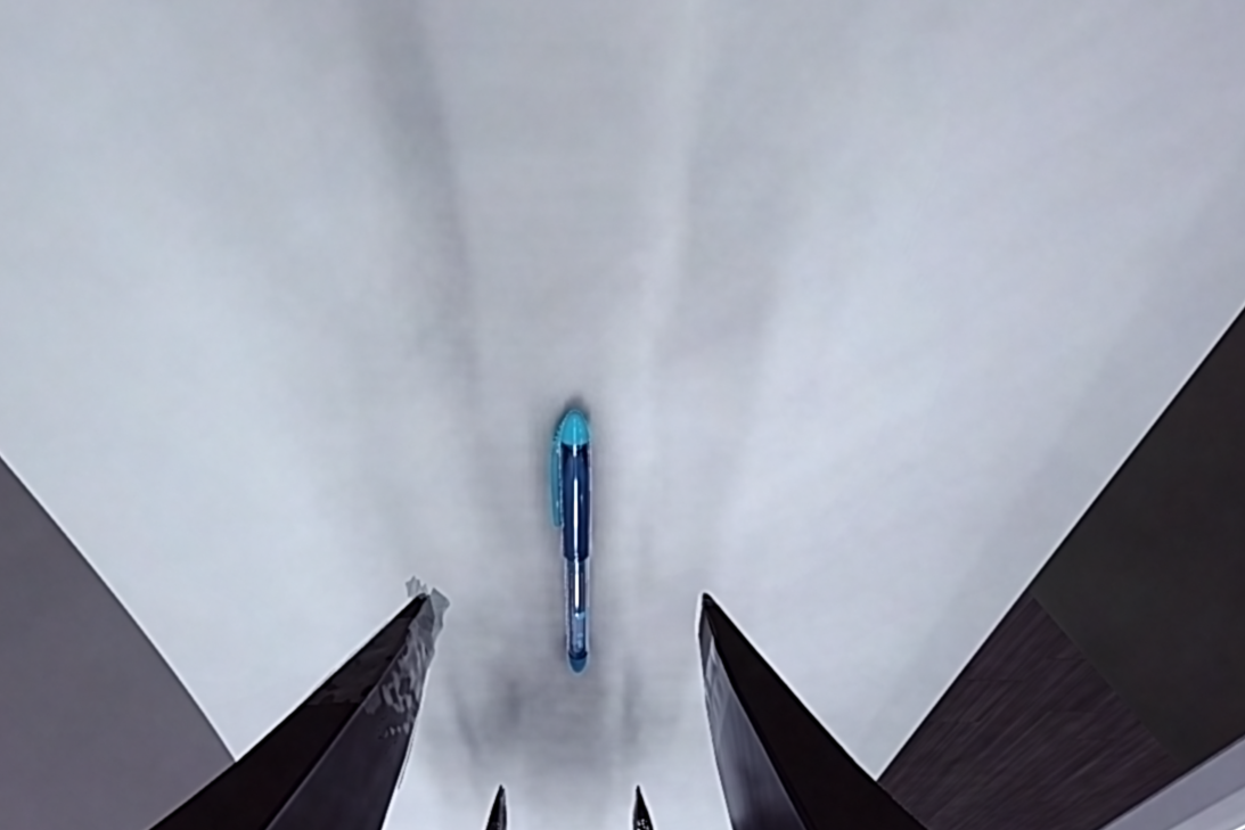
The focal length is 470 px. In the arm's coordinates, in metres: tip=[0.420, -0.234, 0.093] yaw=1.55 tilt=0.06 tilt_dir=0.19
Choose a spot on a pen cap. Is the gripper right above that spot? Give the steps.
Pen cap: pixel (570, 510)
Going straight down, the gripper lands at: (574, 457)
Error right in the picture ~ -0.003 m
Error up in the picture ~ -0.024 m
Picture right, in the arm's axes = (cos(yaw), sin(yaw)) = (cos(1.55), sin(1.55)) = (0.021, 1.000)
Picture up, in the arm's axes = (-sin(yaw), cos(yaw)) = (-1.000, 0.021)
Move = error right * picture right + error up * picture up = -0.003 * (0.021, 1.000) + (-0.024) * (-1.000, 0.021) = (0.024, -0.004) m
Target = tip + move = (0.420, -0.234) + (0.024, -0.004) = (0.444, -0.238) m
Length of the move = sqrt(0.024**2 + (-0.004)**2) = 0.024 m
Lined up (within 0.02 m)? 0.024 >= 0.02, so no
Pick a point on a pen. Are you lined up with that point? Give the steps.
Pen: pixel (574, 609)
Going straight down, the gripper lands at: (574, 457)
Error right in the picture ~ -0.002 m
Error up in the picture ~ -0.083 m
Picture right, in the arm's axes = (cos(yaw), sin(yaw)) = (cos(1.55), sin(1.55)) = (0.021, 1.000)
Picture up, in the arm's axes = (-sin(yaw), cos(yaw)) = (-1.000, 0.021)
Move = error right * picture right + error up * picture up = -0.002 * (0.021, 1.000) + (-0.083) * (-1.000, 0.021) = (0.083, -0.004) m
Target = tip + move = (0.420, -0.234) + (0.083, -0.004) = (0.503, -0.238) m
Length of the move = sqrt(0.083**2 + (-0.004)**2) = 0.083 m
Lined up (within 0.02 m)? 0.083 >= 0.02, so no
